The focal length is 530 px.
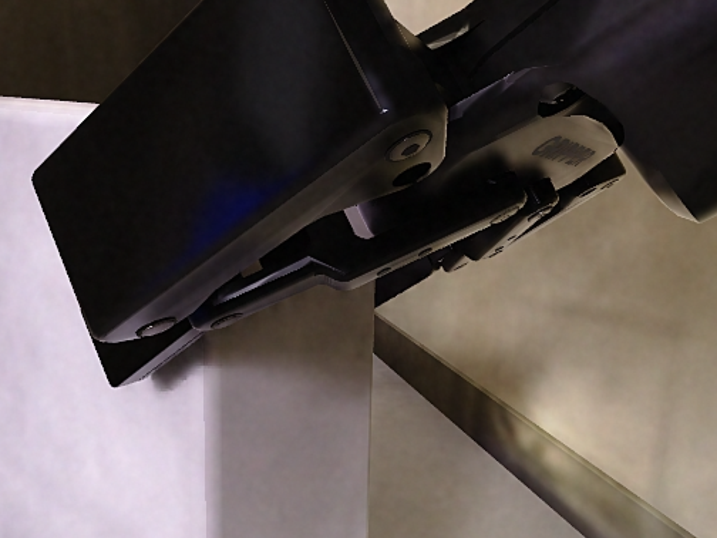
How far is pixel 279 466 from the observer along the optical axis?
15.7cm

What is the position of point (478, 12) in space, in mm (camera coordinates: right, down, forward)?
(19, -39, 80)

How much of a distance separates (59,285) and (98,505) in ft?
0.218

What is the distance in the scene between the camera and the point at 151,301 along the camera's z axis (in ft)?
0.241

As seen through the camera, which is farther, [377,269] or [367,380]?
[367,380]

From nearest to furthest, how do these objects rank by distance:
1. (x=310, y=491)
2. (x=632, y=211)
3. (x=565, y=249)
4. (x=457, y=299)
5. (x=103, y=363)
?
(x=103, y=363) < (x=310, y=491) < (x=632, y=211) < (x=565, y=249) < (x=457, y=299)

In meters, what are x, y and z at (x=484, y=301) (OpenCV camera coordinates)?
(0.134, 0.034, 0.550)

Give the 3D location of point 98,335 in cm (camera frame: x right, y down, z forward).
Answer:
(-3.5, 0.9, 7.8)

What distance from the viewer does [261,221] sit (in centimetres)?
6.4

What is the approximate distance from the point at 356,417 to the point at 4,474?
5.00 inches

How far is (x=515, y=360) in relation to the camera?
50.5cm

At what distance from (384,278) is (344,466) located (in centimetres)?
6.6

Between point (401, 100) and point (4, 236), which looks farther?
point (4, 236)

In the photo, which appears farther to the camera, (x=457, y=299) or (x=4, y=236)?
(x=457, y=299)

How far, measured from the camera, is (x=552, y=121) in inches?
3.38

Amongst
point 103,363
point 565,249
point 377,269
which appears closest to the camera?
point 377,269

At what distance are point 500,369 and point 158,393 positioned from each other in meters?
0.439

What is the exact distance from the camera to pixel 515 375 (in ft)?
1.661

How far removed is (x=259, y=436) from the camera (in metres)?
0.149

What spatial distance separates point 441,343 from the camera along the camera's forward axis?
2.087 ft

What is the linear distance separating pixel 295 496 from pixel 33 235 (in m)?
0.108

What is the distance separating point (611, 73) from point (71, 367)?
0.161 meters

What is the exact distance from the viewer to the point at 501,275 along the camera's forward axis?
1.709 ft
